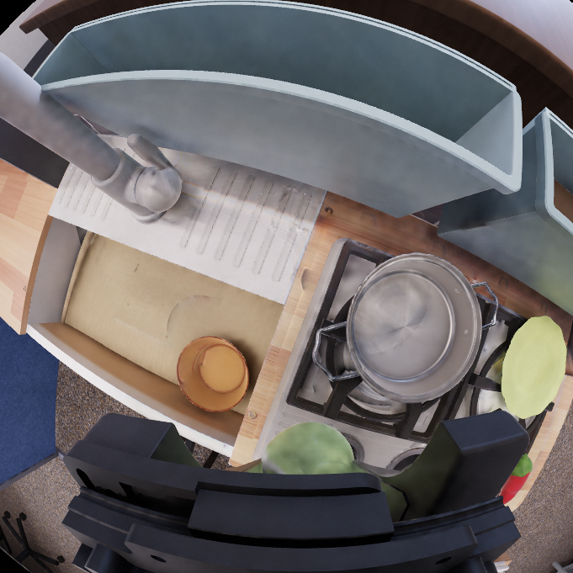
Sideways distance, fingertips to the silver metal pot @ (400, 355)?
Right: 3 inches.
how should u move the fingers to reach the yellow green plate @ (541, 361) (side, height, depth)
Right: 9 inches, up: 1 inch, forward: 2 inches.
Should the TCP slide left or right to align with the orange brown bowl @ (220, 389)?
Left.
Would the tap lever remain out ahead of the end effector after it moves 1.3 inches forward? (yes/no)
Yes.
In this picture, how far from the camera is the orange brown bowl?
12 inches.
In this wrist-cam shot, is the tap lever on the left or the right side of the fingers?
Left.
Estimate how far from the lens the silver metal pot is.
8 inches.
